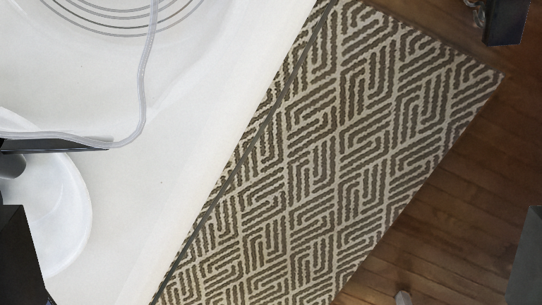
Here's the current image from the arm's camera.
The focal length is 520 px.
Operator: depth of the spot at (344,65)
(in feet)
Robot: 4.1 feet
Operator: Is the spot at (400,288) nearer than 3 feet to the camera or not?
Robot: Nope
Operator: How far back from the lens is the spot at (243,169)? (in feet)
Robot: 4.6 feet
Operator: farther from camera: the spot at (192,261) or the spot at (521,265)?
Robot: The spot at (192,261)
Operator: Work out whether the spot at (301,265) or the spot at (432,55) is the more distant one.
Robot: The spot at (301,265)
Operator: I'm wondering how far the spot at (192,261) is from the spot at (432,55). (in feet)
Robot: 2.9 feet
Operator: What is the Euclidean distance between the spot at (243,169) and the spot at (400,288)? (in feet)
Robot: 2.1 feet
